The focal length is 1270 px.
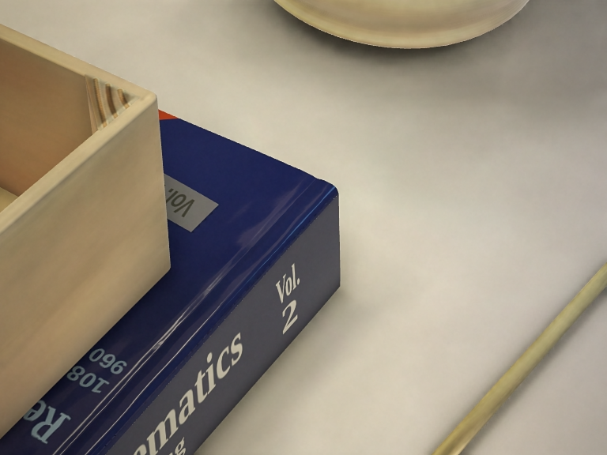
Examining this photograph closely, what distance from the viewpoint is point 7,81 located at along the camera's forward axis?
0.329 metres

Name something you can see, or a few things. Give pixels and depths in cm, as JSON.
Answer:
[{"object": "wooden skewer", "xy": [550, 339], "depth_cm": 38.0}]

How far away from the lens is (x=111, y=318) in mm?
329

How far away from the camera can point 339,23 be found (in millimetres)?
464

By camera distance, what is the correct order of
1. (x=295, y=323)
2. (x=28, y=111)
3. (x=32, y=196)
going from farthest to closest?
(x=295, y=323) > (x=28, y=111) > (x=32, y=196)

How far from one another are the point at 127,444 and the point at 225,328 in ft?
0.141

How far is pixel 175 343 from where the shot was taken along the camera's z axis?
32.8cm

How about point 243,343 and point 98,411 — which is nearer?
point 98,411

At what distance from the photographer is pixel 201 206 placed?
36.3 centimetres

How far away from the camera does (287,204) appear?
0.365 meters

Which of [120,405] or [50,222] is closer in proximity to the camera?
[50,222]

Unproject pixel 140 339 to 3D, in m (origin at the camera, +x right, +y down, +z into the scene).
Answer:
(-0.042, 0.029, 0.329)

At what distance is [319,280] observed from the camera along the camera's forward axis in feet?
1.258

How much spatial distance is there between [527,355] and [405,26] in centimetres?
14.0

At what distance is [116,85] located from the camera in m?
0.306

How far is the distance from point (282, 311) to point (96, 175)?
0.093 m

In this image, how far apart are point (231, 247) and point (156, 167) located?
0.044 meters

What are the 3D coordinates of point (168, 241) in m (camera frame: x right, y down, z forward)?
(-0.036, 0.004, 0.339)
